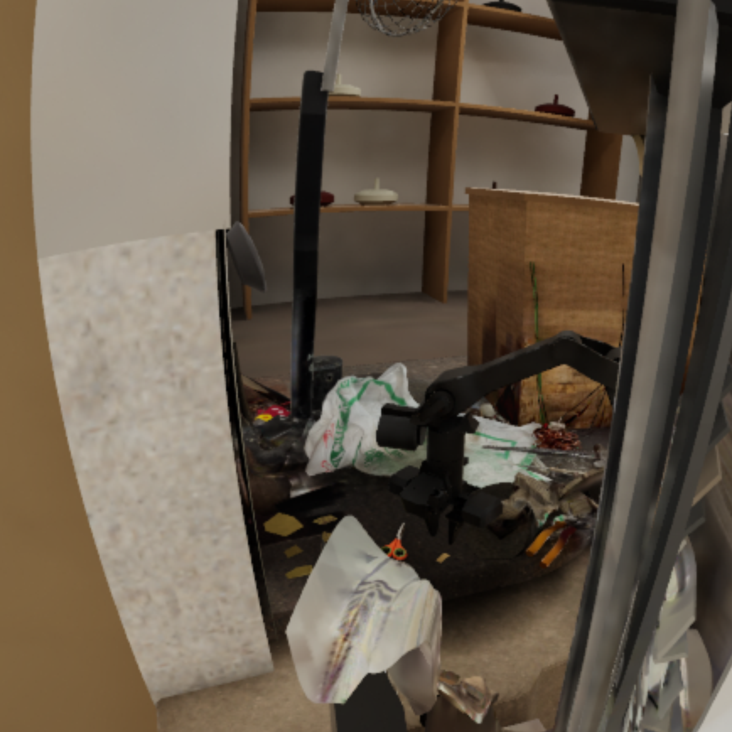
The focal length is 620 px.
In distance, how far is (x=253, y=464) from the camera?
133.0 centimetres

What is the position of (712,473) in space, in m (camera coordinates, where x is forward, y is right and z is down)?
(0.322, 0.202, 0.056)

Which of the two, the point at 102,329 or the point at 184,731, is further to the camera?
the point at 184,731

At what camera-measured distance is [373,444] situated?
1.349m

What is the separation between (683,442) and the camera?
20.9 centimetres

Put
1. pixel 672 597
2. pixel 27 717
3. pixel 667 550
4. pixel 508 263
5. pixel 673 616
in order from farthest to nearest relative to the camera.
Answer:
pixel 508 263 → pixel 27 717 → pixel 672 597 → pixel 673 616 → pixel 667 550

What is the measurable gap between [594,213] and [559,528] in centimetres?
74.4

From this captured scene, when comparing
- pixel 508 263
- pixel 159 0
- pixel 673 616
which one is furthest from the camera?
pixel 508 263

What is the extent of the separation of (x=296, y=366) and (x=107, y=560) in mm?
694

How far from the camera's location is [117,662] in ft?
2.936

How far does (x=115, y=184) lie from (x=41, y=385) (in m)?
0.288

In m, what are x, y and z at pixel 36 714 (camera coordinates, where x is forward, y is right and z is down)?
(0.874, -0.614, 0.535)

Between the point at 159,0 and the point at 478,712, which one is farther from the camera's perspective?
the point at 159,0

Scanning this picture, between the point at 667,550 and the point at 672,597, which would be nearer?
the point at 667,550

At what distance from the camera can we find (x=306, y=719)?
0.773 meters

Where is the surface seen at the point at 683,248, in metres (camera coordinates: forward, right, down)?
(0.191, 0.103, -0.045)

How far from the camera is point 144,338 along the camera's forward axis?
0.690 metres

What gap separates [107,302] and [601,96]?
52.7cm

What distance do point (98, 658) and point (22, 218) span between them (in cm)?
66.3

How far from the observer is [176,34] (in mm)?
603

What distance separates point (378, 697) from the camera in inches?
22.97

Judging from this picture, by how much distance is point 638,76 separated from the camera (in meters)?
0.313

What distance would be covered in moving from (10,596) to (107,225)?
0.567m
